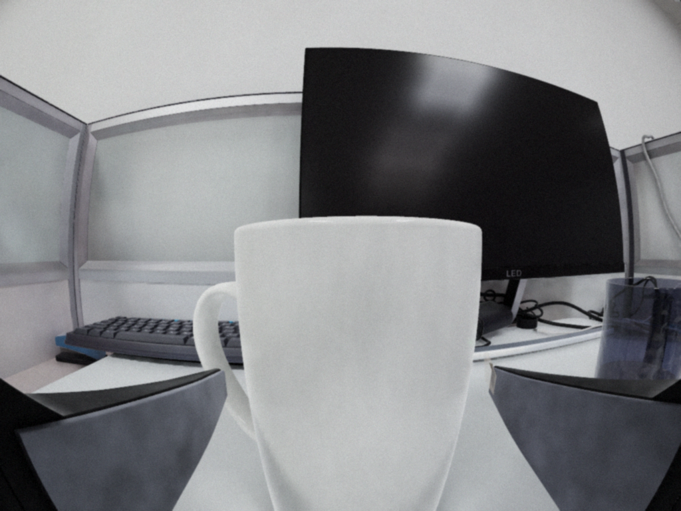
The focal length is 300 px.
What is the depth separation between point (x=416, y=386) and the black keyboard at (x=141, y=333), the farther of the two?
Options: 0.313 meters | 0.222 meters
-> 0.222 meters
depth of the white cup at (x=326, y=313)
Options: 0.062 meters | 0.041 meters
-> 0.062 meters
Quick one: depth of point (x=203, y=498)?
Options: 0.099 meters | 0.058 meters
-> 0.099 meters
Need depth of point (x=68, y=102) from the camera.
Options: 0.413 meters | 0.791 meters | 0.113 meters | 0.216 meters
-> 0.413 meters
Depth difference? point (x=280, y=108) vs. point (x=340, y=104).
Options: 0.080 meters | 0.227 meters | 0.047 meters | 0.134 meters
-> 0.080 meters
